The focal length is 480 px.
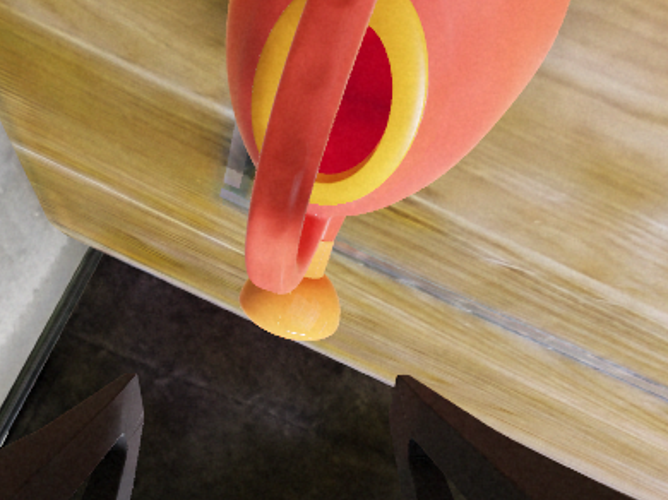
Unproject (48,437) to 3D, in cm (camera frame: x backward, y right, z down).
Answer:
(-6.5, -4.6, 3.0)

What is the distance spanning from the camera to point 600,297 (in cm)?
35.5

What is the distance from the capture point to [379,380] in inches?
25.85

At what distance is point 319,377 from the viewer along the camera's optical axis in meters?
0.64

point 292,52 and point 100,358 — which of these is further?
point 100,358

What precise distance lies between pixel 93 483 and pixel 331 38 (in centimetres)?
10.9

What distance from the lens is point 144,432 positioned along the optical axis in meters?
0.54

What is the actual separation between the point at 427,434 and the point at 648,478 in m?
0.66

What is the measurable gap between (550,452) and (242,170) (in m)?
0.55

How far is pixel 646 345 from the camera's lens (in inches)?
15.15

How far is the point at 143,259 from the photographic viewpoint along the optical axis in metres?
0.56

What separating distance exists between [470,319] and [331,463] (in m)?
0.29

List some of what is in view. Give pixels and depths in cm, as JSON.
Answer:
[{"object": "red watering can", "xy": [423, 31], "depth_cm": 15.0}]

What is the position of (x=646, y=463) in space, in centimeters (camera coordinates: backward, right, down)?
(-56.7, 32.5, 23.8)

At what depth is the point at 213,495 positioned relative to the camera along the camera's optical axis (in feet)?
1.76

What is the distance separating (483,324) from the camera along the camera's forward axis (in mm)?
431
